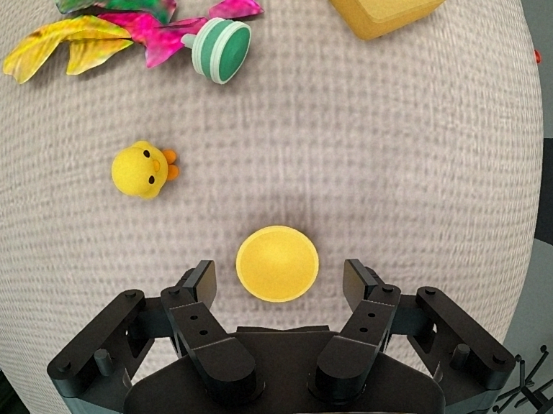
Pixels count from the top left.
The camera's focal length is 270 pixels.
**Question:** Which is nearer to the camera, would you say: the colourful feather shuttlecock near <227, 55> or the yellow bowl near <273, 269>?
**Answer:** The colourful feather shuttlecock.

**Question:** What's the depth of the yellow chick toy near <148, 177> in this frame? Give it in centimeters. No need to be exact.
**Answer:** 13 centimeters.

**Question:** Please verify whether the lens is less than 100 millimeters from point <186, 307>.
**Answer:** Yes.

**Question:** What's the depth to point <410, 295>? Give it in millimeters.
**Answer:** 105 millimeters.

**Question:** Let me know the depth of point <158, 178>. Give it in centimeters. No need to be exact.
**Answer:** 15 centimeters.

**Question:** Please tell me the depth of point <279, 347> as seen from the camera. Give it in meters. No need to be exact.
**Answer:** 0.07 meters.

